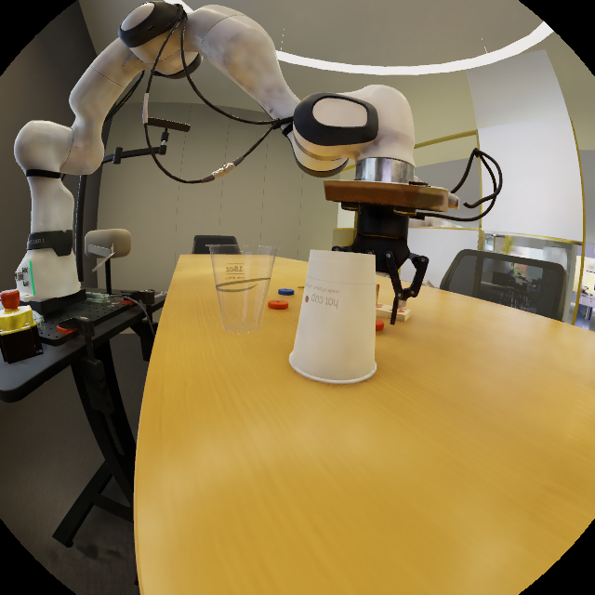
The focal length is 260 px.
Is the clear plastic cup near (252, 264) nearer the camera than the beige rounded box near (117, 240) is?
yes
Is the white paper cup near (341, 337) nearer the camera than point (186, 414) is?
no
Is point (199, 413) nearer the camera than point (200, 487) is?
no
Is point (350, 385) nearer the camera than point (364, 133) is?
yes
